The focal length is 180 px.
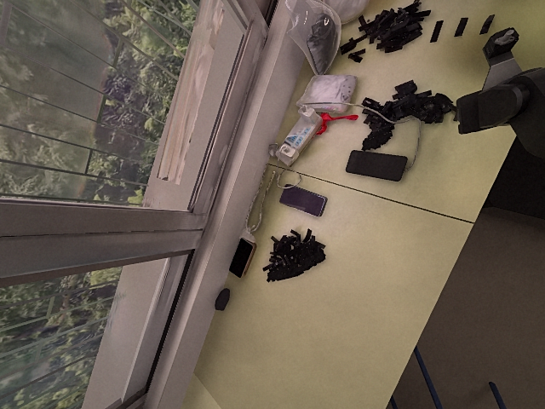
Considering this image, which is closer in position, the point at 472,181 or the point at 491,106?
the point at 491,106

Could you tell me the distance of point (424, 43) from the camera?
50.0 cm

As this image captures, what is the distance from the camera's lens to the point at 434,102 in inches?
18.52

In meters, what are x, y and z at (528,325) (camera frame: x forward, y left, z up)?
(0.830, -1.199, -0.565)

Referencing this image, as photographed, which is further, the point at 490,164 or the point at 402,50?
the point at 402,50

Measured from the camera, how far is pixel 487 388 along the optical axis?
87.1cm

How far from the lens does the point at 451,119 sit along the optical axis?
0.46 m

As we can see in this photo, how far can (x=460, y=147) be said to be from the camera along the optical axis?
0.45m

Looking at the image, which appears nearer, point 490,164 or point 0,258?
point 0,258

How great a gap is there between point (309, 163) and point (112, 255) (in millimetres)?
618

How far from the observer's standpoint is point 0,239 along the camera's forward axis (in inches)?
11.38

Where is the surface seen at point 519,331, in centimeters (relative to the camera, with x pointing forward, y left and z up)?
(84.1, -117.1, -60.1)

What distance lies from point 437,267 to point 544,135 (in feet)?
1.14

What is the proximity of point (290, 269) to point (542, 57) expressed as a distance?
804 mm

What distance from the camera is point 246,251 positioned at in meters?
0.71

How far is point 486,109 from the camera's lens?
0.904 ft

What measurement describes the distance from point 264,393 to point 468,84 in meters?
1.12
